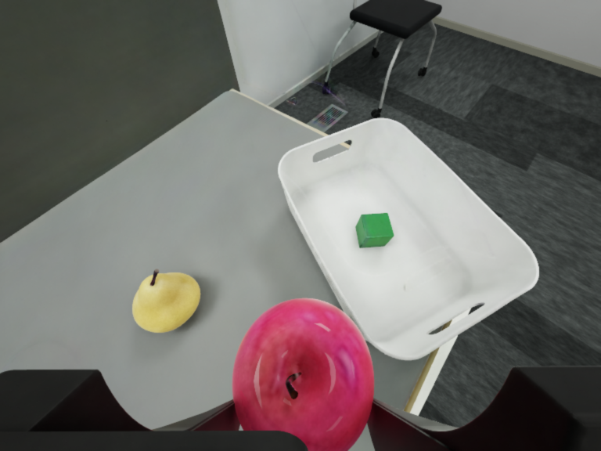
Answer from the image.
the red apple at pixel 309,345 observed depth: 0.117 m
the green cube at pixel 373,236 observed depth: 0.311 m
the office chair at pixel 396,24 observed depth: 1.325 m
the surface at 494,153 observed depth: 1.494 m
the surface at 548,268 observed depth: 1.132 m
the surface at 174,178 observed depth: 0.418 m
depth at the yellow pear at pixel 166,309: 0.256 m
depth to the white box at pixel 430,244: 0.349 m
